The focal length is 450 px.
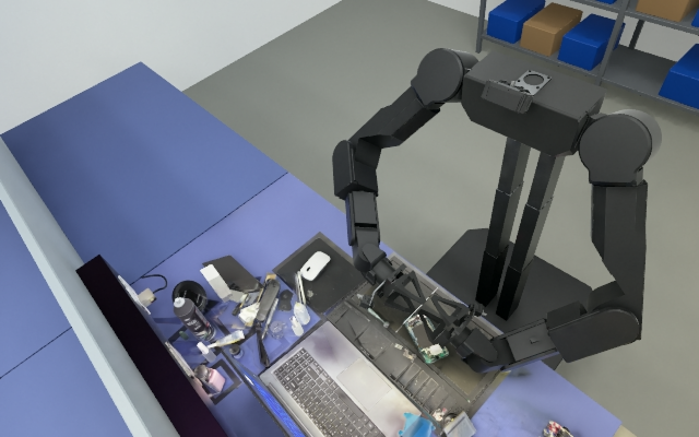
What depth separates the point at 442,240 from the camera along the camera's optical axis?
7.681 feet

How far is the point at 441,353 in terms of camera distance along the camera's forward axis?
120.4cm

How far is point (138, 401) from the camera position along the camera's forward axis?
89.3cm

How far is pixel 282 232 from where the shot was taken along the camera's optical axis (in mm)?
1552

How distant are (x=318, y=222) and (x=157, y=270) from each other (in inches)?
22.06

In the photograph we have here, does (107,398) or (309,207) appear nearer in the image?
(107,398)

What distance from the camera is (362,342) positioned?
1.259m

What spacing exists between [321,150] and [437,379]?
197.6 centimetres

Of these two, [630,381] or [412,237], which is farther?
[412,237]

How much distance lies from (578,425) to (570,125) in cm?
70.5

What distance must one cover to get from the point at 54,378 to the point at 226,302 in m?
0.527

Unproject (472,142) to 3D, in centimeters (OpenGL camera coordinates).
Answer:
(75.2, 46.5, -277.0)

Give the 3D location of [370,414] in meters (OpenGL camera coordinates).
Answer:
(0.053, -0.486, -1.121)

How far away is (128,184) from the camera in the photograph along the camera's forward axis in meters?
1.810

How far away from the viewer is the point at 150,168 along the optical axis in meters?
1.852

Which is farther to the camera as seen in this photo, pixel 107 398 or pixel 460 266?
pixel 460 266

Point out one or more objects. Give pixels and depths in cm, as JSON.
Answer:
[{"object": "dark grey cylindrical container", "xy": [196, 327], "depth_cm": 126.2}, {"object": "grey laptop", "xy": [298, 382], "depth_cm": 118.7}, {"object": "white rounded slab", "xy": [315, 266], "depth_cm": 141.5}]

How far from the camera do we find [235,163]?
1.807m
